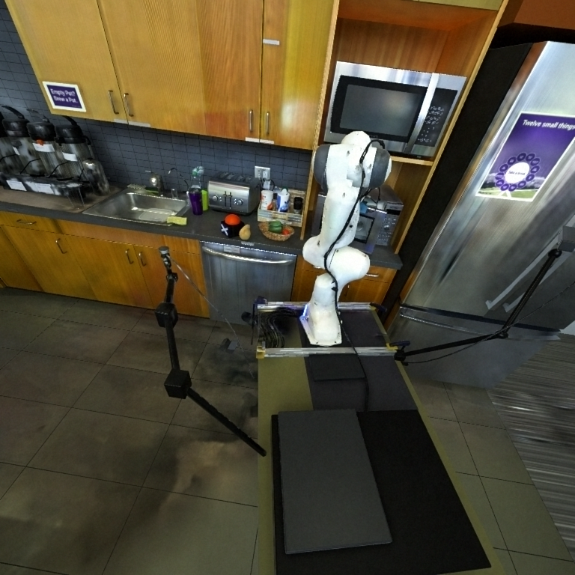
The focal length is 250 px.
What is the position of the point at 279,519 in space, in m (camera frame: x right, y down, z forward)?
(-0.018, 0.535, 0.585)

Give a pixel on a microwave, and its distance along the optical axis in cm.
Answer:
(399,115), 112.8 cm

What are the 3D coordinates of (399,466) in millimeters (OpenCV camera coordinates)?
(307, 490, 695)

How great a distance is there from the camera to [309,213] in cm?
189.2

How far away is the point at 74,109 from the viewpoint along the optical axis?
4.701ft

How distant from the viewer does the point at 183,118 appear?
1399 mm

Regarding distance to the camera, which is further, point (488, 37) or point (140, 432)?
point (140, 432)

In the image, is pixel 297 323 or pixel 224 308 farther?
pixel 224 308

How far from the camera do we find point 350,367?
0.976m

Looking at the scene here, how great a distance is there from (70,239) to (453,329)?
2421 millimetres

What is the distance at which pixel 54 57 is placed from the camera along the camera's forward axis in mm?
1294

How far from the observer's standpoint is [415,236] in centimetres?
137.6

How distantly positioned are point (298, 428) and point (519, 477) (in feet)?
5.361

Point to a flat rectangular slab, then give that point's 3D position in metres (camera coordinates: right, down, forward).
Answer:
(335, 496), at (0.117, 0.505, 0.614)

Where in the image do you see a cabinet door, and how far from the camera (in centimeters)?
[242, 31], 115.1 centimeters

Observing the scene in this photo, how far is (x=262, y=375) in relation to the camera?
0.926m

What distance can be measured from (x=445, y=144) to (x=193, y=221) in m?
1.422

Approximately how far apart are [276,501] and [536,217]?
138.9 centimetres

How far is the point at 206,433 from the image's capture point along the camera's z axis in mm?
1464
